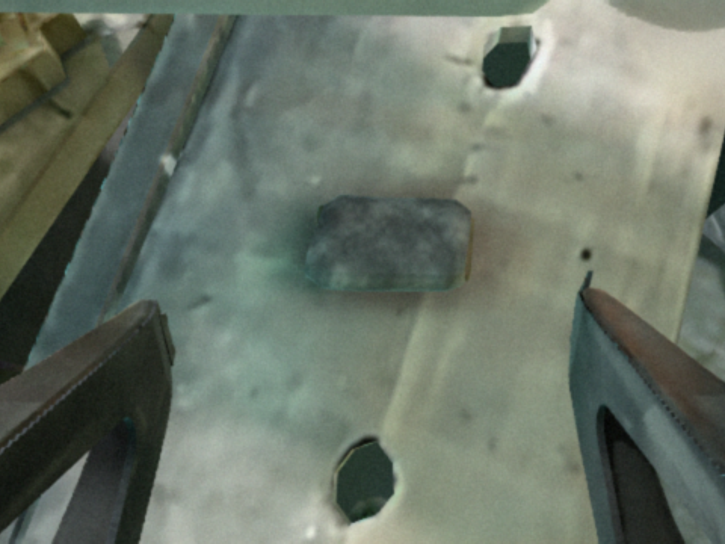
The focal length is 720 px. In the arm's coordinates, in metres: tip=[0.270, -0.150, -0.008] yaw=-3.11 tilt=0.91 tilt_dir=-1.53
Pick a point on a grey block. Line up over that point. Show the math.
Grey block: pixel (407, 254)
Going straight down, the gripper lands at: (387, 367)
Error right in the picture ≈ 0.005 m
Error up in the picture ≈ 0.025 m
Picture right, in the arm's axes = (cos(yaw), sin(yaw)) = (cos(-3.11), sin(-3.11)) = (-1.000, -0.032)
Picture up, in the arm's axes = (-sin(yaw), cos(yaw)) = (0.032, -1.000)
Move = error right × picture right + error up × picture up = 0.005 × (-1.000, -0.032) + 0.025 × (0.032, -1.000) = (-0.004, -0.025) m
Target = tip + move = (0.270, -0.150) + (-0.004, -0.025) = (0.266, -0.175) m
Length of the move = √((-0.004)² + (-0.025)²) = 0.025 m
Already lined up (within 0.02 m)? 0.025 ≥ 0.02, so no
